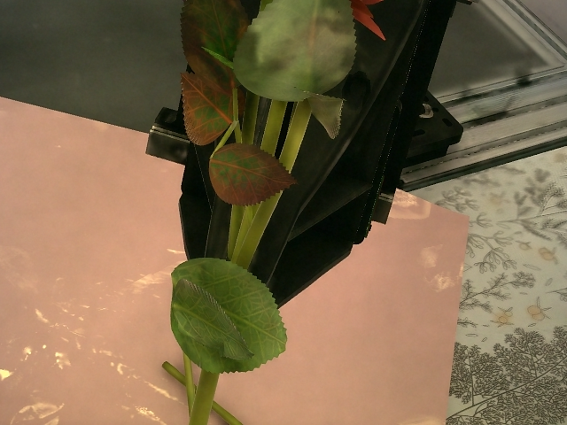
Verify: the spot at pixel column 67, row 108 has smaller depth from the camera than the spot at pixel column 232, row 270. No
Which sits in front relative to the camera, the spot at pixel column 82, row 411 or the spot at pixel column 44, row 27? spot at pixel column 82, row 411
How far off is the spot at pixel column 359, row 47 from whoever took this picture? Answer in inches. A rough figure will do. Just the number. 14
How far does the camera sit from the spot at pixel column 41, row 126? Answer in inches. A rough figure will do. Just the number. 43
